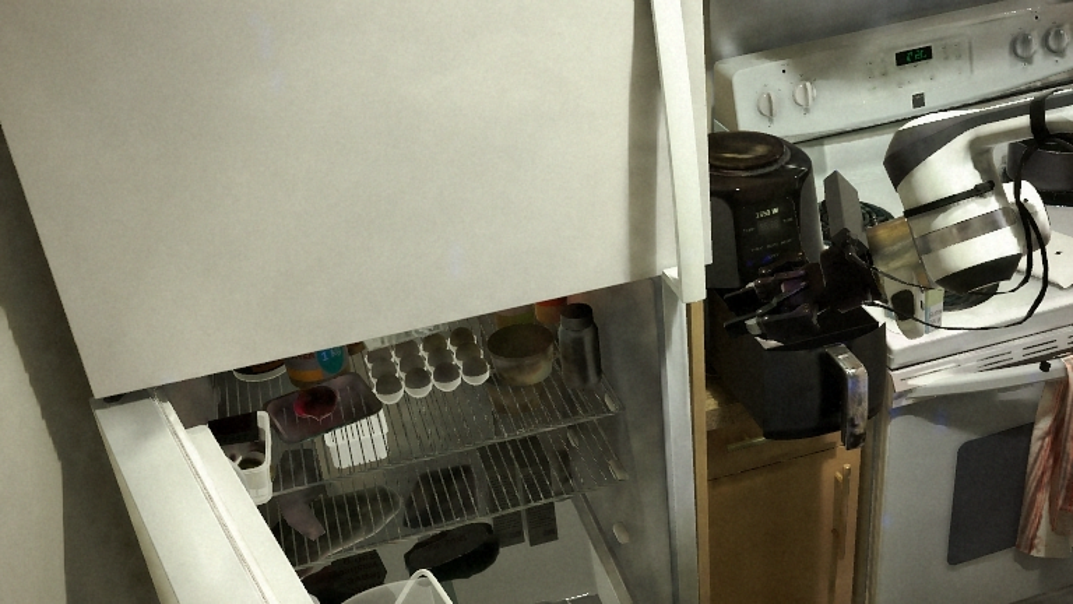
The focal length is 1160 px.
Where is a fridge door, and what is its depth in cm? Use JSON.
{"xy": [214, 508], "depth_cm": 117.9}
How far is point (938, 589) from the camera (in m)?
2.067
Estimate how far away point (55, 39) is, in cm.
114.9
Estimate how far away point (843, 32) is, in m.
2.260
